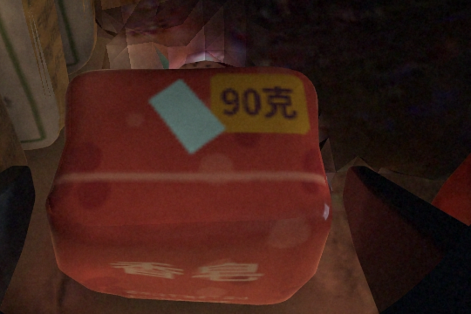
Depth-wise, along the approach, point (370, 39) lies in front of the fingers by 0.042 m.
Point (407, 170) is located 0.078 m from the end effector's fingertips.
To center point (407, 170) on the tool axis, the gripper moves 0.071 m right and 0.014 m down.
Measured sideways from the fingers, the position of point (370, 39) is 0.055 m right.
